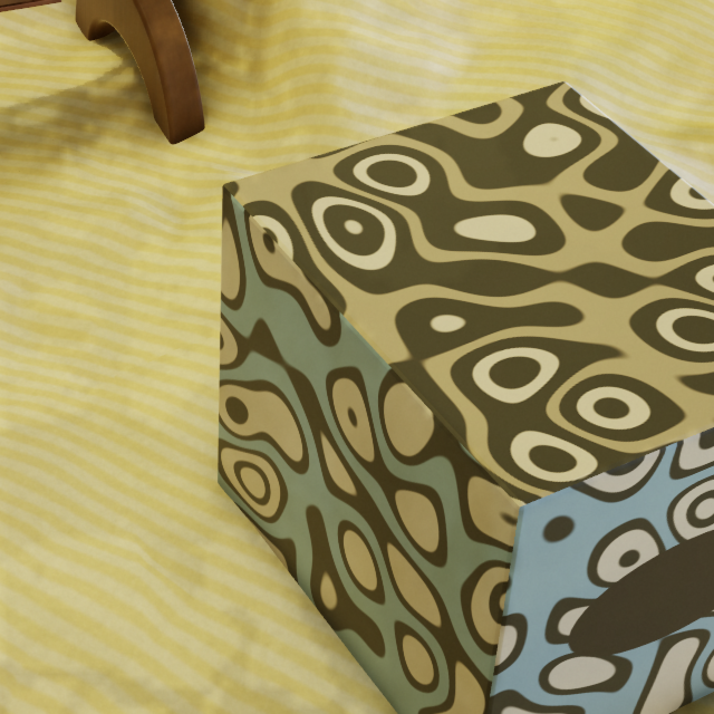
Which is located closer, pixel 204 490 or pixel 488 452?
pixel 488 452

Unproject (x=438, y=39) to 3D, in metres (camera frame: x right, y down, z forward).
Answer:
(0.029, -0.114, 0.712)

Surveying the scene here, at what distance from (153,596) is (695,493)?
0.521 feet

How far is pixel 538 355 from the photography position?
45.3 centimetres

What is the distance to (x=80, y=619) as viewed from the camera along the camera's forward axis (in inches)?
20.76

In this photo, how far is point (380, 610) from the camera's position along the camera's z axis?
49.3 centimetres

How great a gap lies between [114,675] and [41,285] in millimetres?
181

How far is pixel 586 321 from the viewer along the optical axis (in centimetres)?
46.4

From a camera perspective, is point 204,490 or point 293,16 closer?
point 204,490

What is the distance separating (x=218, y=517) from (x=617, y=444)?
15.6cm

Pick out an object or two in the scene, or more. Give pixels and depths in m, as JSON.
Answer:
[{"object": "brown game rack", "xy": [146, 25], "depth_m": 0.718}]

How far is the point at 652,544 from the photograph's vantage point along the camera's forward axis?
454 mm

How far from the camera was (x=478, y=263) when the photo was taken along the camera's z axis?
0.478m

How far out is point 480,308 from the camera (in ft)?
1.526

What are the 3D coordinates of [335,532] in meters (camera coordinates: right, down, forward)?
(-0.006, 0.045, 0.503)

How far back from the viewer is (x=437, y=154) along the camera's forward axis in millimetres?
512

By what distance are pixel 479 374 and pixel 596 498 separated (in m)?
0.040

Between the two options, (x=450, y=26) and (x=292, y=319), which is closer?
(x=292, y=319)
